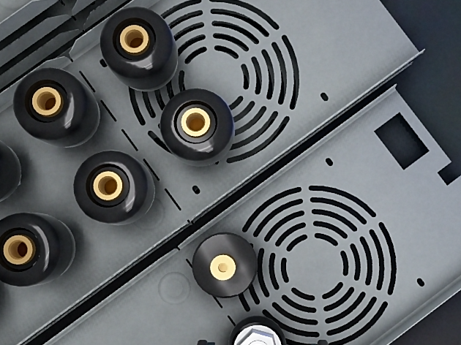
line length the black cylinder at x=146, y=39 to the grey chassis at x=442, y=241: 17 centimeters
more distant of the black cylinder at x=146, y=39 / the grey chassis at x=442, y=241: The grey chassis
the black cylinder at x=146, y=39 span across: 3 centimeters
